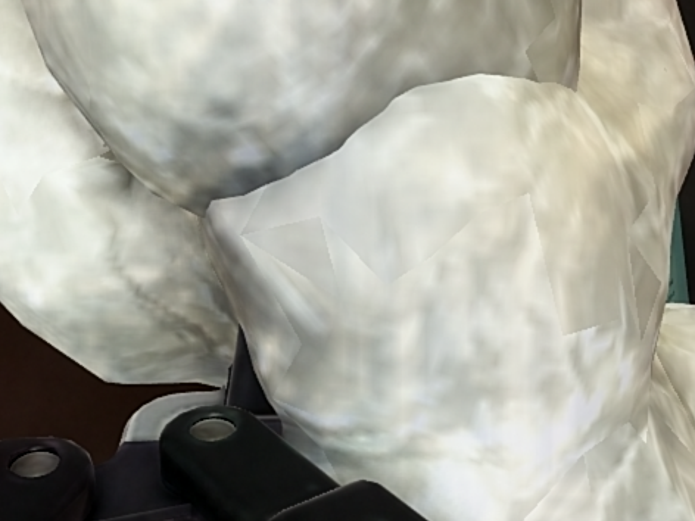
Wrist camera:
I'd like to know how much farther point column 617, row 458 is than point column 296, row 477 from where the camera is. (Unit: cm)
That's about 2.2 cm.
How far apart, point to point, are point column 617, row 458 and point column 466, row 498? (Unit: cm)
2.4 cm
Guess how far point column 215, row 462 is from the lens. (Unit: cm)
Estimated at 11.1 cm.
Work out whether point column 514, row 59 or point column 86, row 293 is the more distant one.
Looks like point column 86, row 293.
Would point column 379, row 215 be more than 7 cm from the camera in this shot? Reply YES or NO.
YES
